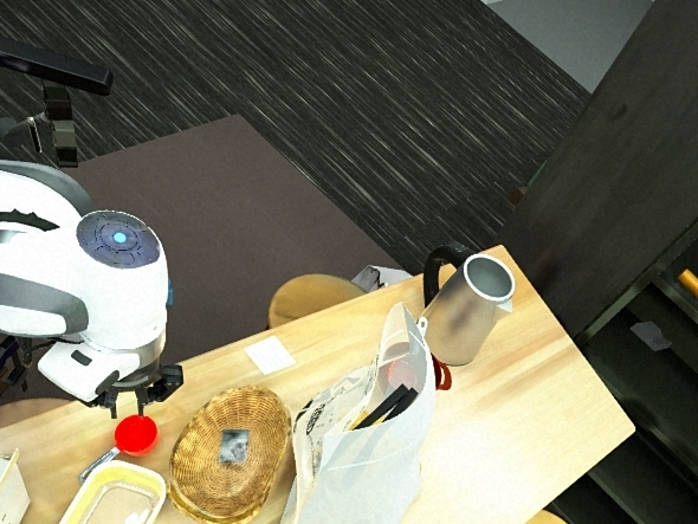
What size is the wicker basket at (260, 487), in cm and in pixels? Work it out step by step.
Actual span ≈ 22.6 cm
Edge pixels: (198, 512), (261, 387)
Span in pixels = √((261 - 198)² + (512 - 387)²) = 140 px
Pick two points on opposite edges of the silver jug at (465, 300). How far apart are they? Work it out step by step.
Actual span ≈ 25.5 cm
Edge pixels: (455, 366), (473, 251)
Span in pixels = √((473 - 455)² + (366 - 251)²) = 116 px
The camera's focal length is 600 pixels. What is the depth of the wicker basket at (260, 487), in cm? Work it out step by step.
Depth = focal length · actual span / span in pixels = 600 · 22.6 / 140 = 96.9 cm
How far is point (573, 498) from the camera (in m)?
2.35
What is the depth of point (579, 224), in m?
1.63
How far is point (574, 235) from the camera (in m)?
1.65
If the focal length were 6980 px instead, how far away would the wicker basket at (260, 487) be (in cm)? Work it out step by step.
Depth = focal length · actual span / span in pixels = 6980 · 22.6 / 140 = 1126.8 cm
